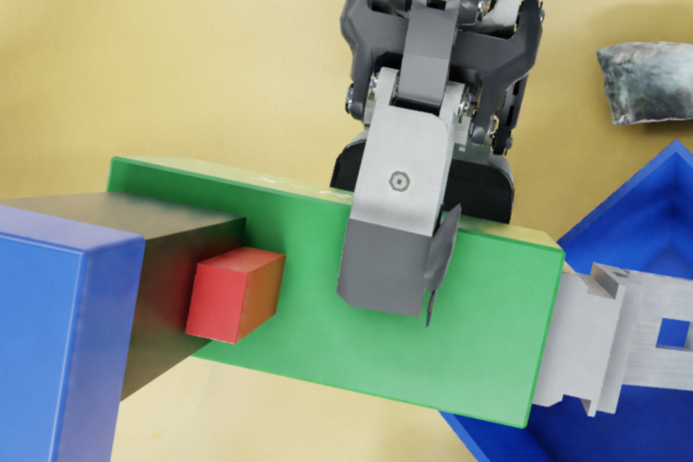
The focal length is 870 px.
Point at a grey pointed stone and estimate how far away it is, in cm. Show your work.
Pixel: (677, 85)
Endpoints: (671, 42), (678, 120)
Size in pixels = √((678 - 671)² + (120 - 42)²) = 78 px
Physical size ≈ 3.4 cm
Distance from the camera = focal length × physical size / size in pixels = 870 × 3.4 / 78 = 37.9 cm
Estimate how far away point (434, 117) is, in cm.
20.0
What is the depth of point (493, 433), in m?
0.335
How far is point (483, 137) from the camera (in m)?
0.212
